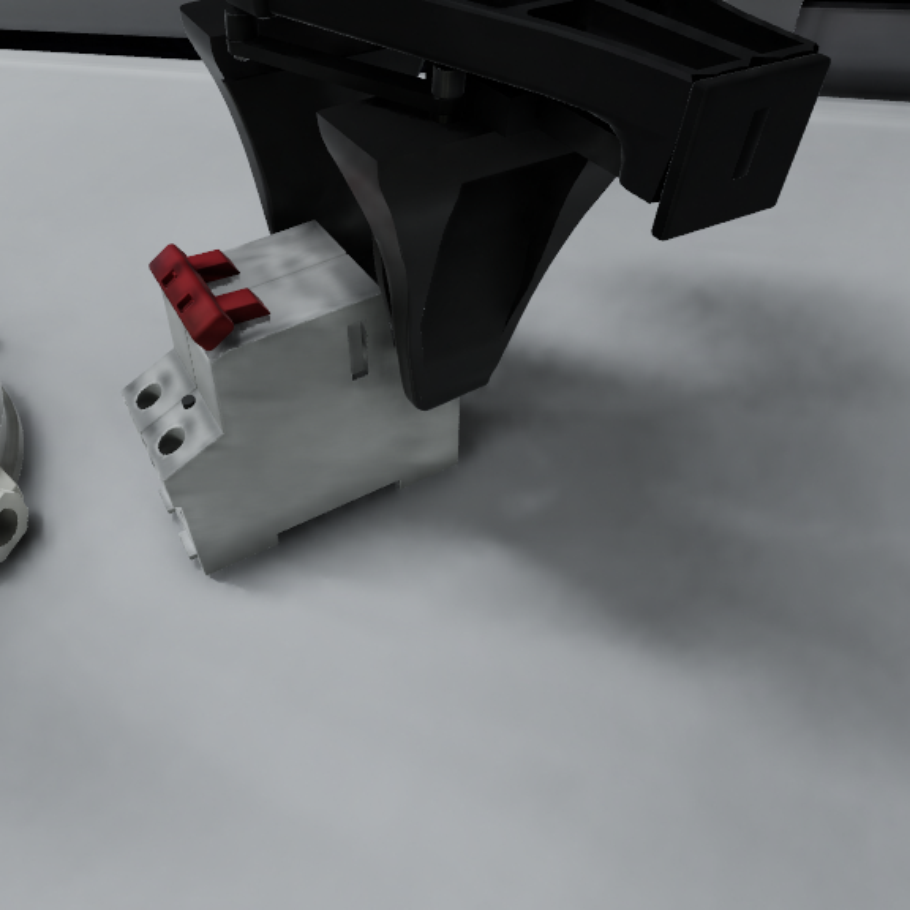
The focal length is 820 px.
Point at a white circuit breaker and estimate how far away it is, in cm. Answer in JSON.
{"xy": [277, 398], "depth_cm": 17.6}
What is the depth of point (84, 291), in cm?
29.4
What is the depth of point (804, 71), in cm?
9.2
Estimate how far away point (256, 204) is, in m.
0.325
